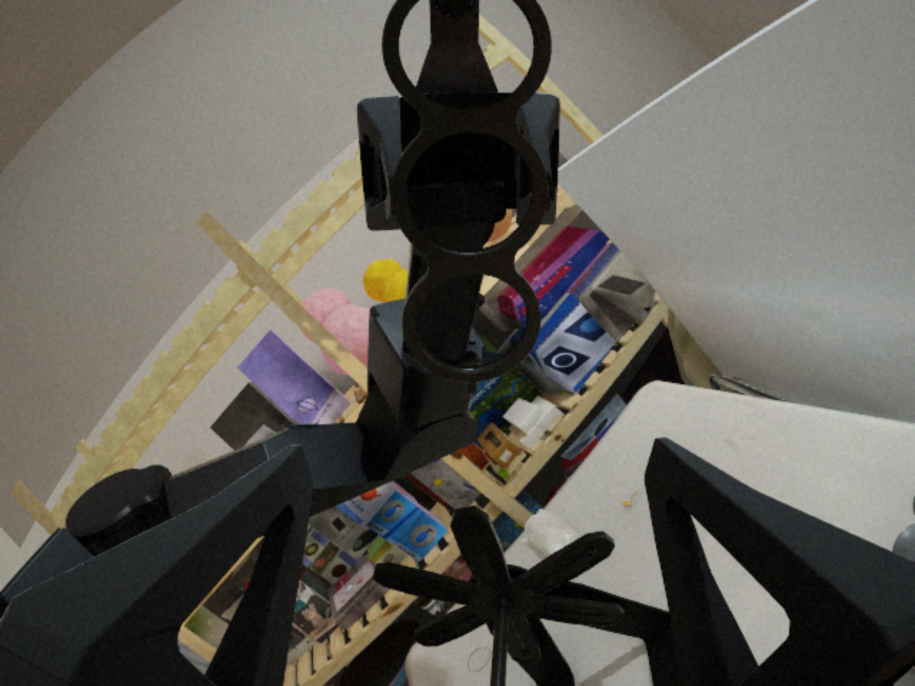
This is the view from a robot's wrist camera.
In the approach direction, what's the distance between the fingertips and the ring strip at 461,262? (in cm) Leave out the unit.
Answer:
8.3
How much does the wrist need to advance for the fingertips to be even with the black star-shaped rack at 518,599? (in cm) Leave out the unit.
Answer:
15.0
Teleop here — fingers closer to the point at 481,543 or the point at 481,75?
Answer:
point at 481,75
Which direction, left or right, aligns the end effector with the black star-shaped rack at 518,599?
Answer:
right
Estimate how far from the lens the point at 438,13 is. (in cm) Leave out the unit.
Answer:
20.0
How should I move — left/right, up/down — so the gripper aims at the ring strip? (in cm)
Answer:
left: 0.5 / up: 2.0
What up/down adjustment of the end effector, in its own frame, centers it on the black star-shaped rack at 518,599? (in cm)
Answer:
down: 33.0
